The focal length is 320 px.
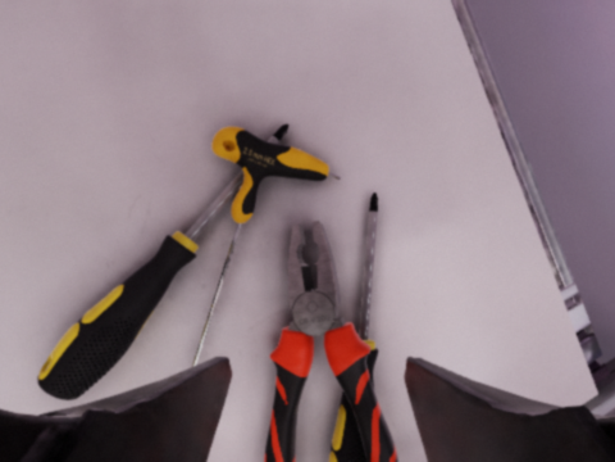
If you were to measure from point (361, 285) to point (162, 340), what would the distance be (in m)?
0.13

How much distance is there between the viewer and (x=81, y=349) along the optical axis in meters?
0.17

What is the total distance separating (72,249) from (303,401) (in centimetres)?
17.2

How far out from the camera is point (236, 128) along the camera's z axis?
0.628ft

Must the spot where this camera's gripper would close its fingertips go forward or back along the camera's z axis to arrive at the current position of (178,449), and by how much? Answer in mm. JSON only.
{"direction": "back", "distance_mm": 41}

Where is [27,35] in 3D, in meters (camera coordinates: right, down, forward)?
(-0.169, -0.118, 0.200)

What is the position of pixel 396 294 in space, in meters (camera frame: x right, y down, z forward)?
(0.066, 0.046, 0.230)

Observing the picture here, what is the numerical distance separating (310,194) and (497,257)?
159 mm

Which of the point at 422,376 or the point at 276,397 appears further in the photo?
the point at 276,397

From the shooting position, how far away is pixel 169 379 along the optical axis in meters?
0.10

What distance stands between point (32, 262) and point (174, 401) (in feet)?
0.54

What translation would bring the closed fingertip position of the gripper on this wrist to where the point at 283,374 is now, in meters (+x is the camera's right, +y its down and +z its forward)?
(-0.019, 0.034, 0.060)

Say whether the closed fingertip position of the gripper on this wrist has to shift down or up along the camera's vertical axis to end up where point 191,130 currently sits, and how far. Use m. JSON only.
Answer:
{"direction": "up", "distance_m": 0.118}

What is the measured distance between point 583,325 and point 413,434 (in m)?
0.19

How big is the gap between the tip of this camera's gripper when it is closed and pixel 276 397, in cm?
8.3

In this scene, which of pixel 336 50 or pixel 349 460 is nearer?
pixel 349 460

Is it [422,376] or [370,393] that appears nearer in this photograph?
[422,376]

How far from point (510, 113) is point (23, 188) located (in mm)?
398

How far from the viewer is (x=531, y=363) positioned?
24.6 cm

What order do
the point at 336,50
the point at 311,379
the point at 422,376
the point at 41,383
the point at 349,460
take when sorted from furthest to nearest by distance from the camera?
the point at 336,50 → the point at 311,379 → the point at 349,460 → the point at 41,383 → the point at 422,376

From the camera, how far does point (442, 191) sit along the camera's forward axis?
0.24 meters

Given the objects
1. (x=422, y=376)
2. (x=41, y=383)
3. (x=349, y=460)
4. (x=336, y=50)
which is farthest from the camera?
(x=336, y=50)

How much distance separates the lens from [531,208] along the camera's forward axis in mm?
278

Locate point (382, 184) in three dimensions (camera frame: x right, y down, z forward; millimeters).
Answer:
(57, -35, 234)

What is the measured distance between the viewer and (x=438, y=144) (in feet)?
0.81

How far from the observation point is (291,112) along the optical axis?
0.23 m

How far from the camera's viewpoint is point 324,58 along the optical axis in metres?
0.23
